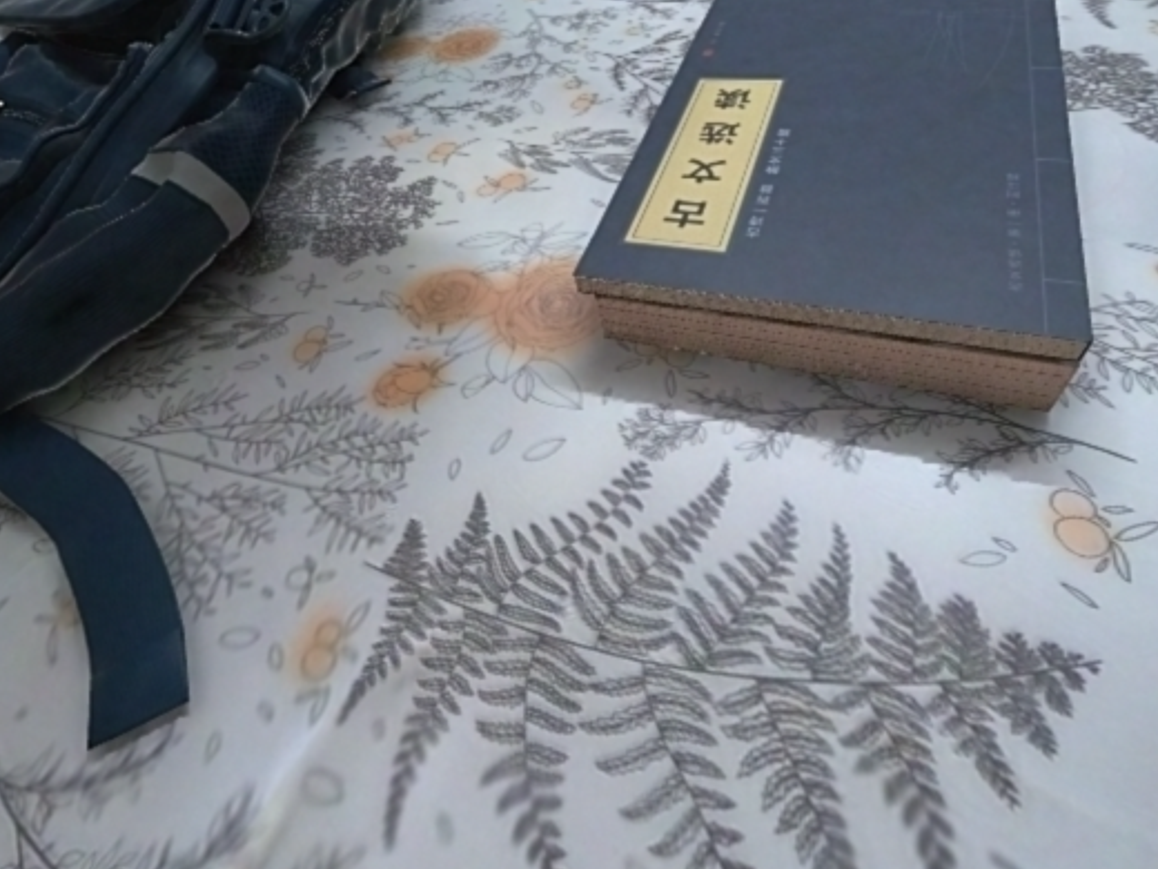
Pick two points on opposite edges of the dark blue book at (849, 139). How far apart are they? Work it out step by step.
Real span: about 12.8 cm
Edges: (654, 112), (1073, 170)
Span in pixels = sqrt((1073 - 654)^2 + (170 - 112)^2) = 423 px
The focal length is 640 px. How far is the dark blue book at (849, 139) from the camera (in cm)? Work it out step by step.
Depth = focal length * real span / span in pixels = 640 * 12.8 / 423 = 19.4 cm
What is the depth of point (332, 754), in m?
0.14
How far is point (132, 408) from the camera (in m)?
0.22
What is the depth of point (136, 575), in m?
0.17
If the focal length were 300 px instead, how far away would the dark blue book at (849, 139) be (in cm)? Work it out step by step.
Depth = focal length * real span / span in pixels = 300 * 12.8 / 423 = 9.1 cm
